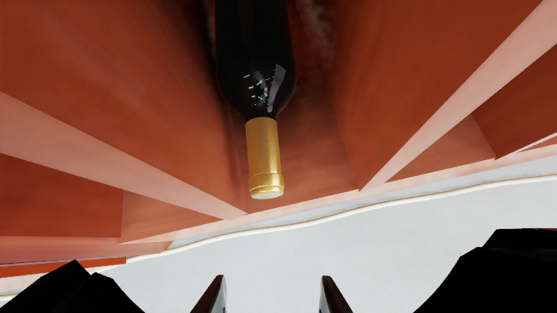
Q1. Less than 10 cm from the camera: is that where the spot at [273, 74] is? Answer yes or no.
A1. No.

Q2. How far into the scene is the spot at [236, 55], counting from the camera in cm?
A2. Roughly 18.4 cm.

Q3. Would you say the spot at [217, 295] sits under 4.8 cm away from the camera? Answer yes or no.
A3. No.

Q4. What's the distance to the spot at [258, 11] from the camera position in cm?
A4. Roughly 19.7 cm.

